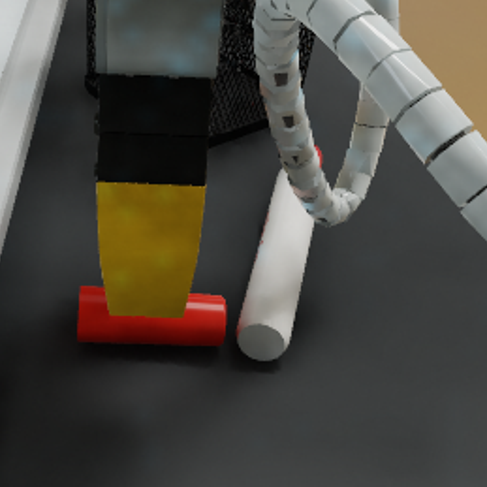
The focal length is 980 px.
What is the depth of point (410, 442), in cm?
27.1
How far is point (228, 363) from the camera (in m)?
0.29
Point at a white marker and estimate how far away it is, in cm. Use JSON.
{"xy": [264, 333], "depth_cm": 28.7}
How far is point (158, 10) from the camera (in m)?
0.22
